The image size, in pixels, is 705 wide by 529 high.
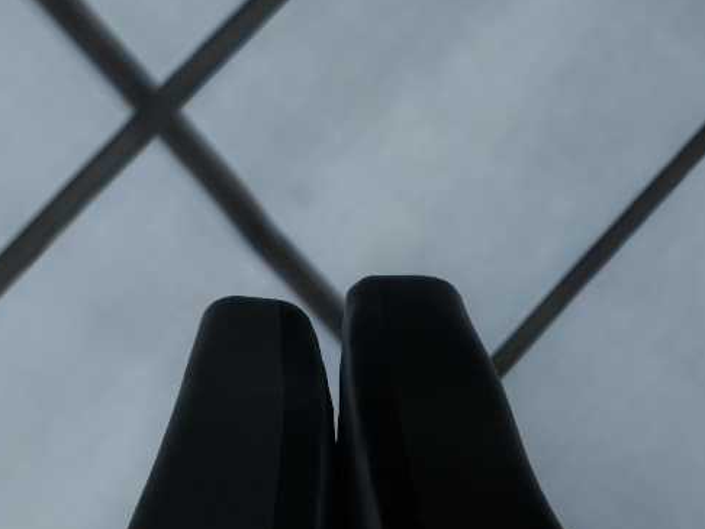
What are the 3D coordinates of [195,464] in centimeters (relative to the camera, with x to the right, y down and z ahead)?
(-0.7, 0.9, 8.0)

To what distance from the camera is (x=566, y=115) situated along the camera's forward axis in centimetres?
15.1

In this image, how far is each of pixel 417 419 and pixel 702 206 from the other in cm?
8.4

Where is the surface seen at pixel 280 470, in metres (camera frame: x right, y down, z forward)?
(-0.003, 0.009, 0.080)

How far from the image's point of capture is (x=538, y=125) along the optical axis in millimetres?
150

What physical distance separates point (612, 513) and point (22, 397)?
60 millimetres

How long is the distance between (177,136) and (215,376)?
0.050m

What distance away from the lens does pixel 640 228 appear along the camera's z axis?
157mm

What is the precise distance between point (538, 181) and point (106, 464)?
0.044 m

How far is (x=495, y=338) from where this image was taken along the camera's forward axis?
5.97 inches

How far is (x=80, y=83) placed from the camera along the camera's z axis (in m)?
0.130

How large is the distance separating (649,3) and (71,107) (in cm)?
5.3

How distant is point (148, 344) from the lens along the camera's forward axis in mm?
137

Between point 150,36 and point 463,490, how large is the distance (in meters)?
0.063

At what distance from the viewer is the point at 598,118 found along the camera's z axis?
0.152 meters

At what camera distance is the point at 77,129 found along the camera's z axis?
0.130 meters

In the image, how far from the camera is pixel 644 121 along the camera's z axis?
0.508ft

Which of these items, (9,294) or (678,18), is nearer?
(9,294)

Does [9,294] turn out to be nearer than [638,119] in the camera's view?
Yes

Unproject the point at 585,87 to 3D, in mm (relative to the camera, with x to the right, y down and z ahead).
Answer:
(20, -15, 151)
